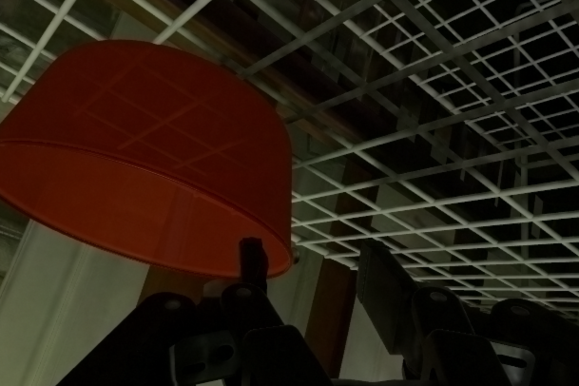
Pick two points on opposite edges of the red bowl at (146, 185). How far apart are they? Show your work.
True span ~ 9.0 cm
Edges: (13, 107), (291, 200)
Span in pixels = sqrt((291 - 13)**2 + (200 - 107)**2) = 293 px
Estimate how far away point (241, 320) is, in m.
0.109
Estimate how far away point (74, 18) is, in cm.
14.7
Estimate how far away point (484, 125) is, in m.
0.815
